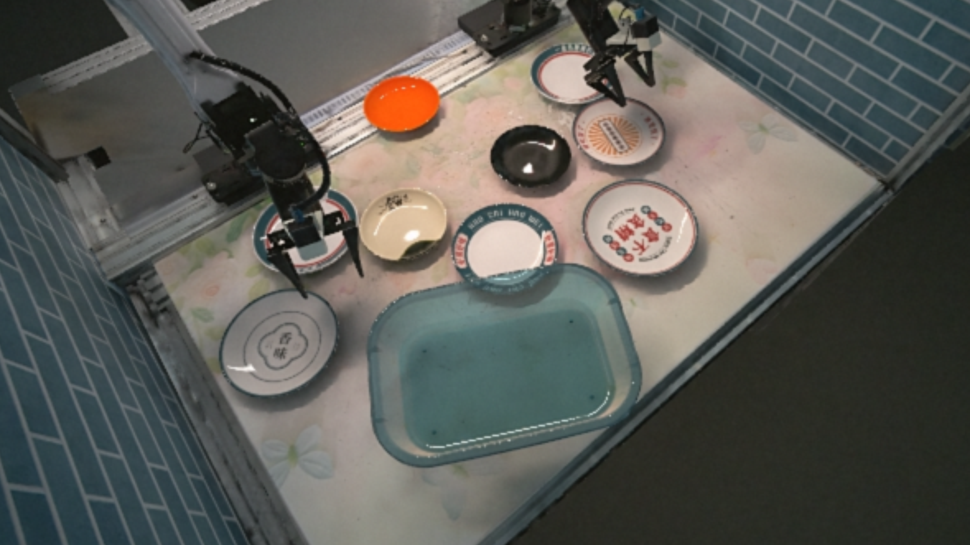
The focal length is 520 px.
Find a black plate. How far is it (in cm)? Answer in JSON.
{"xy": [509, 160], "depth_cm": 98.6}
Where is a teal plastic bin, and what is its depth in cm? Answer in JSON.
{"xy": [501, 340], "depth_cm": 81.5}
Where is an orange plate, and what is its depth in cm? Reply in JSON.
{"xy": [415, 99], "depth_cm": 106.1}
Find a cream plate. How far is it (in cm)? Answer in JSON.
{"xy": [425, 219], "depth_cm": 92.3}
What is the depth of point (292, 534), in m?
0.708
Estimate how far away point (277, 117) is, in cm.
62.3
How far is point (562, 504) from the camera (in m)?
1.410
